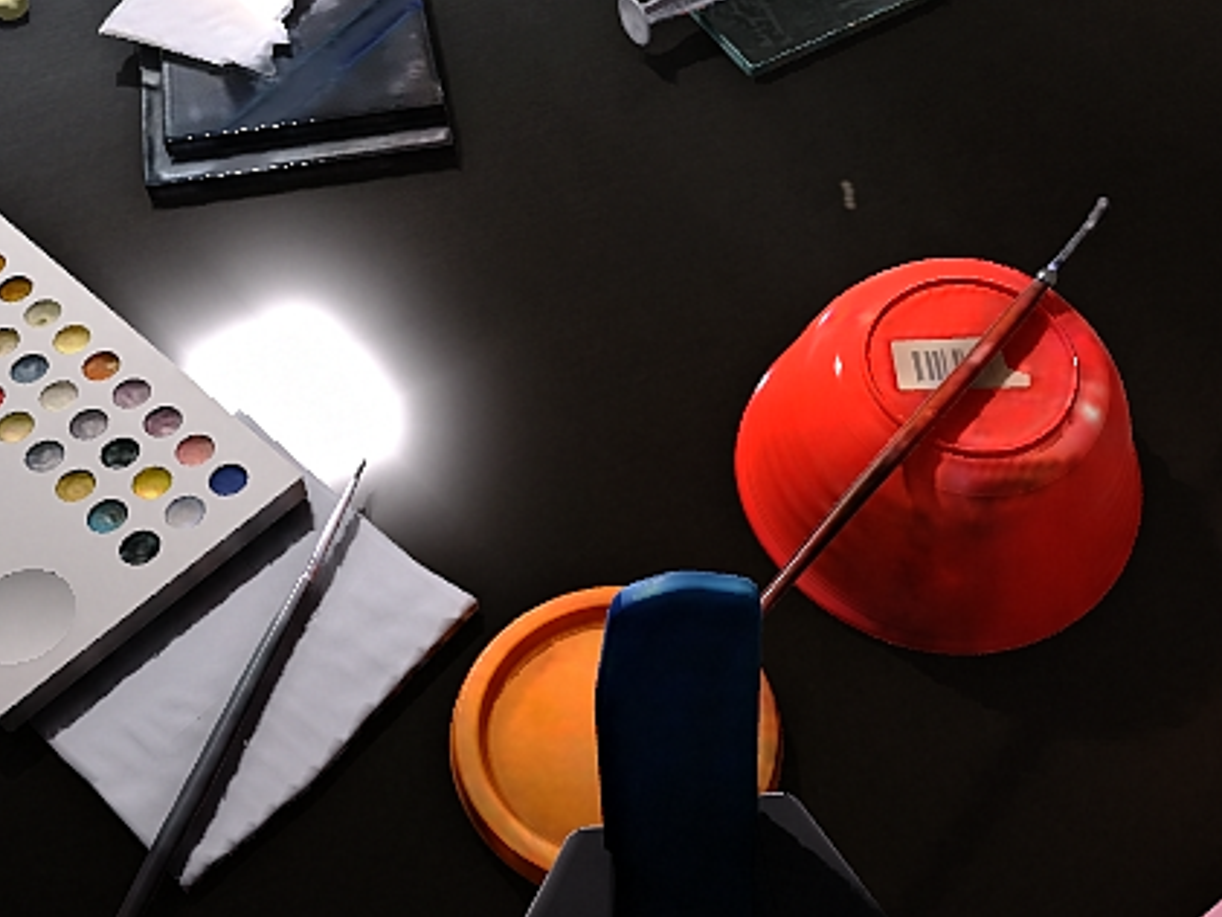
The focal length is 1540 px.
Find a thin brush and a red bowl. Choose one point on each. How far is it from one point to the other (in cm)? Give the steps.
Thin brush: at (889, 451), depth ≈ 36.9 cm
Red bowl: at (982, 480), depth ≈ 37.4 cm
Gap in the image plane ≈ 2.4 cm
Depth gap = 37.4 - 36.9 = 0.5 cm
Distance = sqrt(gap in the image plane^2 + depth gap^2) = sqrt(2.4^2 + 0.5^2) = 2.5 cm
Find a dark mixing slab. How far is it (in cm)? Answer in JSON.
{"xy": [349, 13], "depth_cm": 51.6}
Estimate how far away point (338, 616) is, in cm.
39.6
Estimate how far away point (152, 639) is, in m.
0.392
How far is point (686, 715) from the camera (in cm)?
9.4
